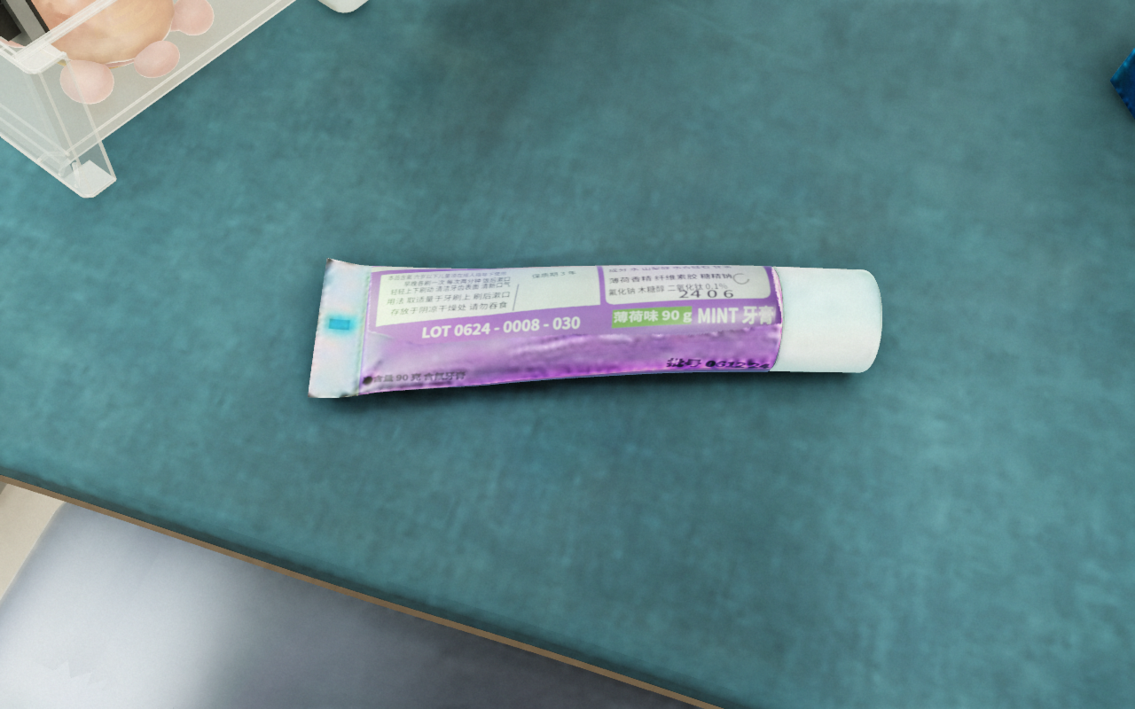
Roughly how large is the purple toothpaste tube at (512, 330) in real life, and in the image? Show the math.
Physical span ~ 13.7 cm
Opposite edges: (317, 327), (780, 336)
Span in the image = sqrt((780 - 317)**2 + (336 - 327)**2) = 463 px
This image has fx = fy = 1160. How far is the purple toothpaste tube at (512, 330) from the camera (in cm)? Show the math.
Distance from the camera = focal length * physical span / span in the image = 1160 * 13.7 / 463 = 34.3 cm
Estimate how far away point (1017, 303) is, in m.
0.38
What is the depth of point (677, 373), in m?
0.36
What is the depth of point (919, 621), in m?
0.32
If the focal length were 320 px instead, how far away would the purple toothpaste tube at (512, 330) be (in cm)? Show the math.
Distance from the camera = focal length * physical span / span in the image = 320 * 13.7 / 463 = 9.5 cm
